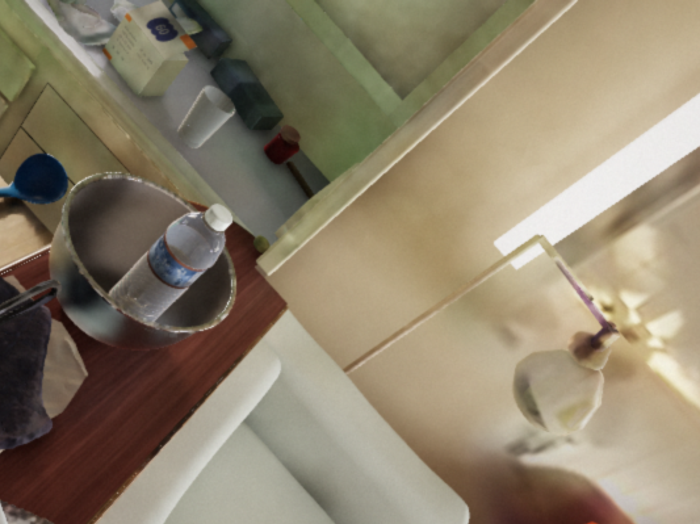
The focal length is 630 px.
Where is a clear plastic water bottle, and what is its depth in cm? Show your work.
Location: (172, 251)
Edge pixels: (152, 247), (190, 284)
Span in pixels = sqrt((190 - 152)**2 + (284 - 247)**2) = 53 px
Real span ~ 5.9 cm
Distance = focal length * real span / span in pixels = 630 * 5.9 / 53 = 70.1 cm
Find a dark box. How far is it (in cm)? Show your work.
Location: (238, 87)
Edge pixels: (221, 58), (271, 129)
Span in pixels = sqrt((271 - 221)**2 + (129 - 58)**2) = 87 px
Real span ~ 22.3 cm
Distance = focal length * real span / span in pixels = 630 * 22.3 / 87 = 161.5 cm
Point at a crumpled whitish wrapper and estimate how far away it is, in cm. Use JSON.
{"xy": [72, 25], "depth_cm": 135.0}
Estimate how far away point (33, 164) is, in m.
0.993
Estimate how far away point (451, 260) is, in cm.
185.5
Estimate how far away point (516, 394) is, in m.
1.687
